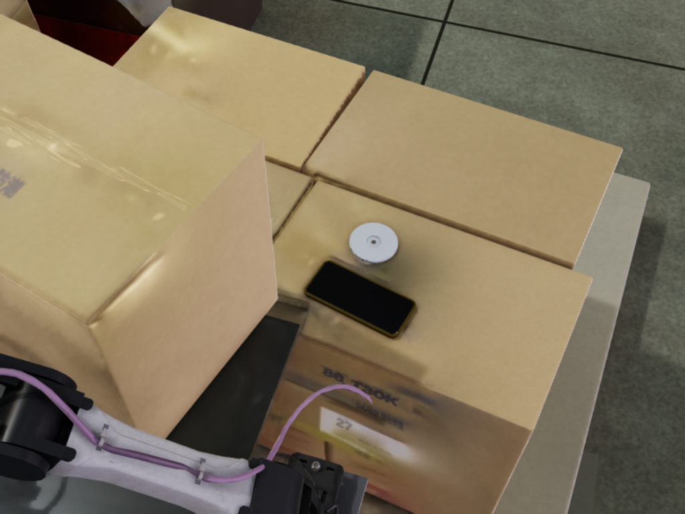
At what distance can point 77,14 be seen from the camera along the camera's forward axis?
7.249 ft

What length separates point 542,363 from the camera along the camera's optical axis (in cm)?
120.0

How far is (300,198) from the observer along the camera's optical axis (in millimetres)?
1387

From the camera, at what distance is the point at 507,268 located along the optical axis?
1302 millimetres

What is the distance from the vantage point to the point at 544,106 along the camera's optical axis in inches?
98.02

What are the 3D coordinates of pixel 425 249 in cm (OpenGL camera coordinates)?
(13.6, 1.1, -132.1)

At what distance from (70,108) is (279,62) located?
0.69 meters

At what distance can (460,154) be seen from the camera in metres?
1.44

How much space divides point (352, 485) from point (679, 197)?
1.64 metres

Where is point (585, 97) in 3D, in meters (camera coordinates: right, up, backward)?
(0.758, 0.497, -2.516)

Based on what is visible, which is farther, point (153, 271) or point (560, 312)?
point (560, 312)

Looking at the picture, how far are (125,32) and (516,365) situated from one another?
1.53 metres

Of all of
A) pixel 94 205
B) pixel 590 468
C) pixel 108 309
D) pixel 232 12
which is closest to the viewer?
pixel 108 309

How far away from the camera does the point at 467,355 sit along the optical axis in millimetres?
1206

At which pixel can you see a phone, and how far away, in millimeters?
(368, 308), 1242 millimeters

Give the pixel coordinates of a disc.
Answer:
(388,243)

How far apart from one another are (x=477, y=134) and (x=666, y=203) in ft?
3.42

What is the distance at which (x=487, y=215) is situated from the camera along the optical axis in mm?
1355

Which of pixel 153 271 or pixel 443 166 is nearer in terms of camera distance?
pixel 153 271
